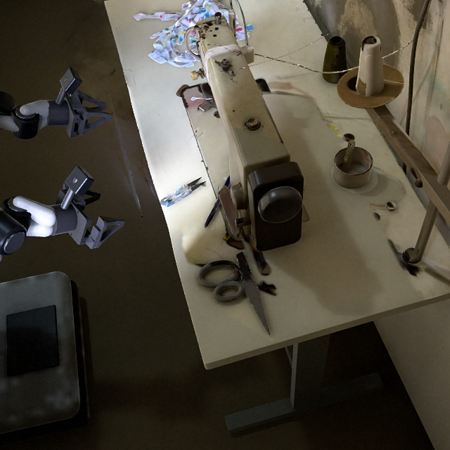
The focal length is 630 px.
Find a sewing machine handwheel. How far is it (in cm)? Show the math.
Pixel: (278, 210)
Opposite edges: (260, 214), (300, 194)
Size in the image = √((300 - 260)² + (214 - 194)²) = 45 px
Physical size ≈ 7.9 cm
Depth = focal length · physical size / size in the image = 630 · 7.9 / 45 = 110.6 cm
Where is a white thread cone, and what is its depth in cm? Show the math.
Pixel: (372, 68)
Opposite edges: (369, 36), (369, 96)
Size in the image = 96 - 36 = 60 px
Physical size ≈ 11.0 cm
Depth = focal length · physical size / size in the image = 630 · 11.0 / 60 = 115.5 cm
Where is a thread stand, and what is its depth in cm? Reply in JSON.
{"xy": [389, 89], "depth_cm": 116.4}
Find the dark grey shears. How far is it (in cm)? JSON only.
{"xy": [252, 298], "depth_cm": 121.8}
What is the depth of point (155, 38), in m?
1.69
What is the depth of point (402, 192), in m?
1.35
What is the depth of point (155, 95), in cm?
156.2
